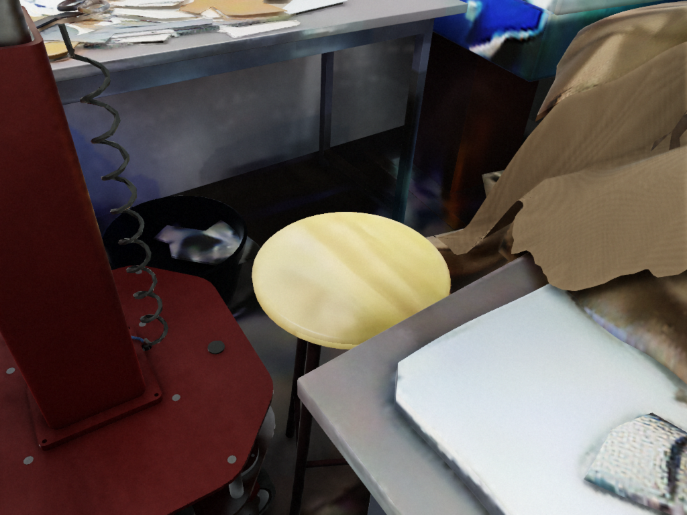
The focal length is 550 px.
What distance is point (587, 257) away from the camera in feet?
1.48

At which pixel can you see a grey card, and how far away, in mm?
(85, 35), 990 mm

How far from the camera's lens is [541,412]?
36.9 cm

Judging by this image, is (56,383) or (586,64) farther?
(56,383)

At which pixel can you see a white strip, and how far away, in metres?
(250, 30), 1.091 metres

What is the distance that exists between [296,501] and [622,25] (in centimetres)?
89.7

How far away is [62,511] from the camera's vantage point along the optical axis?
700 millimetres

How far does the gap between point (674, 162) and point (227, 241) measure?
109.8 cm

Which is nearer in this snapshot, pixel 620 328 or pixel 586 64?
pixel 620 328

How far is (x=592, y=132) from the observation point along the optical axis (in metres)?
0.63

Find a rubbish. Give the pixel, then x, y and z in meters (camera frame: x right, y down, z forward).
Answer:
(195,247), at (-0.367, -0.026, 1.356)

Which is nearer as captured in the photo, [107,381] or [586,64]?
[586,64]

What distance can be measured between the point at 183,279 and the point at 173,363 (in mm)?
203

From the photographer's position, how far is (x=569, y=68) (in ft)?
2.35

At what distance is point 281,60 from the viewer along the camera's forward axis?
1.18 metres

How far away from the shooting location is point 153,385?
0.84 metres

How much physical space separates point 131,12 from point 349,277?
0.76 meters

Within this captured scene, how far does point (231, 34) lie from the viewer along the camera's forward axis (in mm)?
1068

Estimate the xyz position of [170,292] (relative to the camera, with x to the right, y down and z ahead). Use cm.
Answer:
(-32.2, 6.4, 101.8)

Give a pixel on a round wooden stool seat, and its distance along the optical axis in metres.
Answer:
[313, 280], 0.734 metres

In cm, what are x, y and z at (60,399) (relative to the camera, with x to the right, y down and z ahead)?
(-38.6, 19.5, 74.7)
